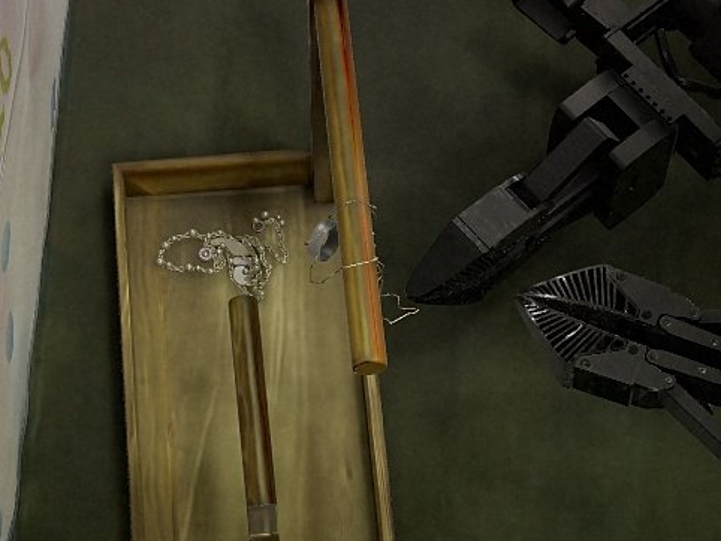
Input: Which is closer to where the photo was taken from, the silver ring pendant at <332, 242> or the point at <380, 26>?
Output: The silver ring pendant at <332, 242>.
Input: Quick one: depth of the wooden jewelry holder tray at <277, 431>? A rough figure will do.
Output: About 5 feet.
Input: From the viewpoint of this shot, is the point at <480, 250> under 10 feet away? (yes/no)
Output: Yes.
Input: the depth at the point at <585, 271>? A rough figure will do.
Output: About 4 feet.
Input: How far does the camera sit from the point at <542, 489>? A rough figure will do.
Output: About 5 feet.
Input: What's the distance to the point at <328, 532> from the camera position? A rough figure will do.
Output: About 5 feet.
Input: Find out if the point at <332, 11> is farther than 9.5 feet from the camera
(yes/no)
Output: No.
